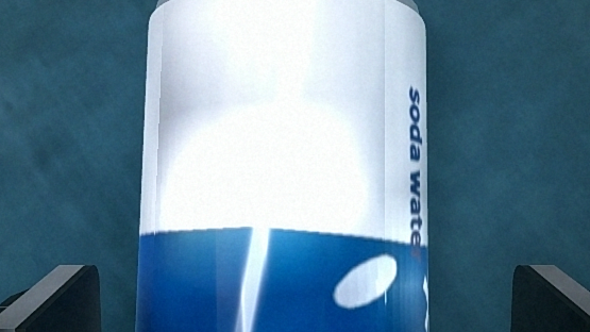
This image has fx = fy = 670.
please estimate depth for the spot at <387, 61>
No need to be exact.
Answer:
It's about 5 in away.
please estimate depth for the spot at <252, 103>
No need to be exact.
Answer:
It's about 5 in away.
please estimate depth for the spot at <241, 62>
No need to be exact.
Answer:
It's about 5 in away.
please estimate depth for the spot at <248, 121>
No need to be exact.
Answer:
It's about 5 in away.
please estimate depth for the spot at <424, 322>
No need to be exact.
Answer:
It's about 5 in away.
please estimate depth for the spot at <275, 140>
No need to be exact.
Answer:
It's about 5 in away.
